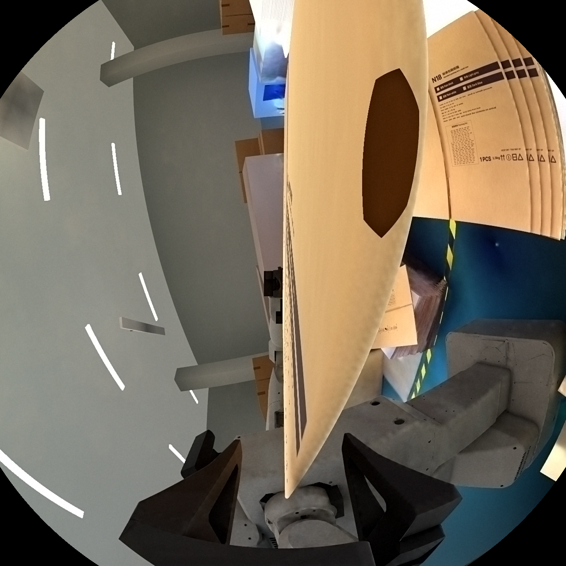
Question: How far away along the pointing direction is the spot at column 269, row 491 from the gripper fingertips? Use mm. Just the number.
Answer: 188

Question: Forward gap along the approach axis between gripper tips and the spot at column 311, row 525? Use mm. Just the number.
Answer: 97

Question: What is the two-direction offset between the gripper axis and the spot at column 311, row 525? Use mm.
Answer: 45 to the right, 350 down

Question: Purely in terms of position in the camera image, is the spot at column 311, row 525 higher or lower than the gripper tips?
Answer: lower

